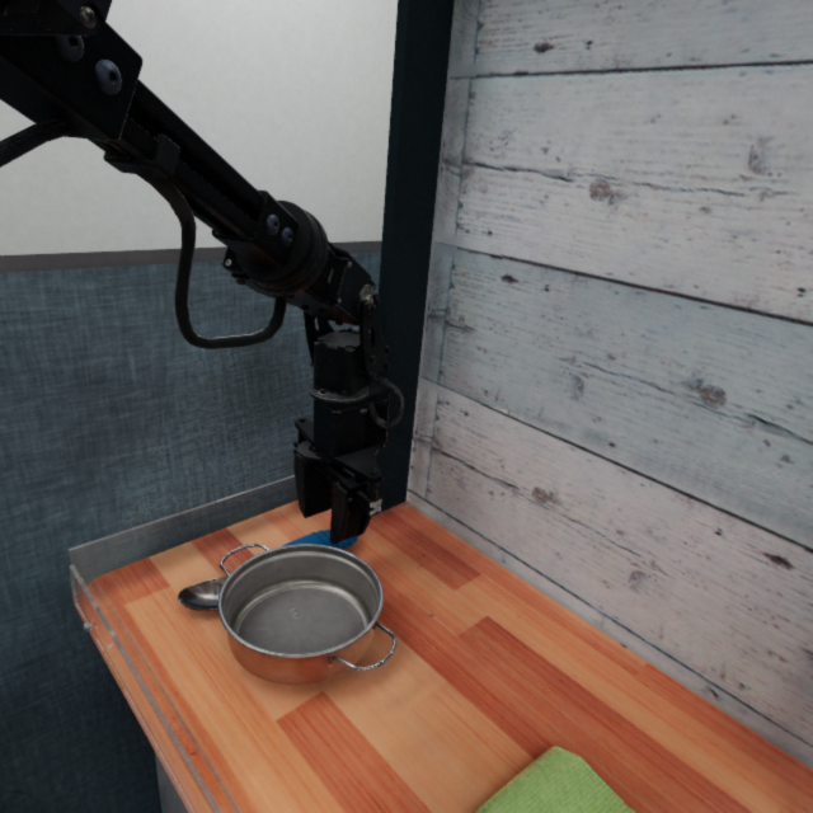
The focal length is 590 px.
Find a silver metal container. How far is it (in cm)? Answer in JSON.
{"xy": [278, 612], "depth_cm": 38.4}
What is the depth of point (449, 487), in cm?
47.7
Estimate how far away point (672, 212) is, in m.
0.304
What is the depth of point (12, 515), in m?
0.398
